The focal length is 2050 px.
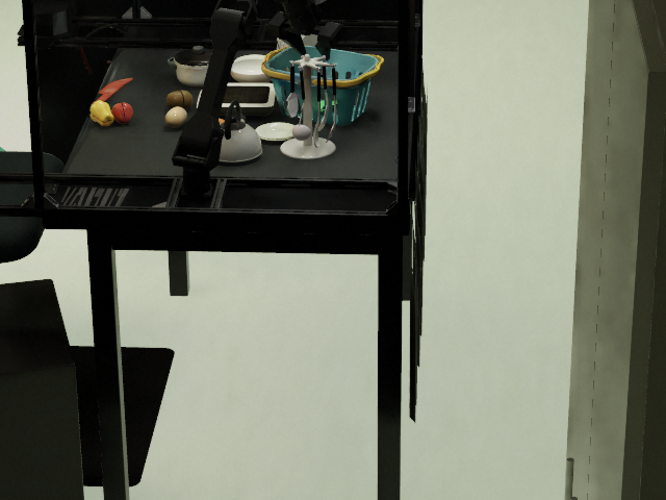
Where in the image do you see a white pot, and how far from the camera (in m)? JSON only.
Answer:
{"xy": [191, 77], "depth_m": 4.898}

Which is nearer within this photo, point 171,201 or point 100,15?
point 171,201

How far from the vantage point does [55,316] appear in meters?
4.40

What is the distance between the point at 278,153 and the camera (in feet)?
14.91

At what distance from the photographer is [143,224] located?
4240mm

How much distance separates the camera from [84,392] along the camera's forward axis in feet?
16.81

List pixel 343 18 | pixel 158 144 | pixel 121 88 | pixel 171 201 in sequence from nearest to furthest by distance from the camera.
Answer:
pixel 171 201, pixel 158 144, pixel 121 88, pixel 343 18

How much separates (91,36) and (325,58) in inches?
42.69

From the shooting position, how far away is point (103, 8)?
210.25 inches

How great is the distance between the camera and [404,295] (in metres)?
5.56

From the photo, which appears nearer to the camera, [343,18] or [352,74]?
[352,74]

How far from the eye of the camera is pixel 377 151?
455.1cm

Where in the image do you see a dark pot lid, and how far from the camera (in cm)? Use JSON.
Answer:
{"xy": [194, 54], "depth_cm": 491.3}

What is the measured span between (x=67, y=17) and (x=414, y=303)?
1.44 m

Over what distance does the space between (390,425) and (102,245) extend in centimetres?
73.7

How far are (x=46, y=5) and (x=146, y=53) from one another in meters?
0.30

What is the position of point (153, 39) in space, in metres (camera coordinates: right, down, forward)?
(-0.453, -0.532, 5.173)

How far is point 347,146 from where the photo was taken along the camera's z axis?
457.9cm

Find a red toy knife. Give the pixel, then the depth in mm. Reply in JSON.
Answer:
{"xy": [108, 90], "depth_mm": 4893}

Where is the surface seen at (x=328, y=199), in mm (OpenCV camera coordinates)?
(-10, -106, 4322)
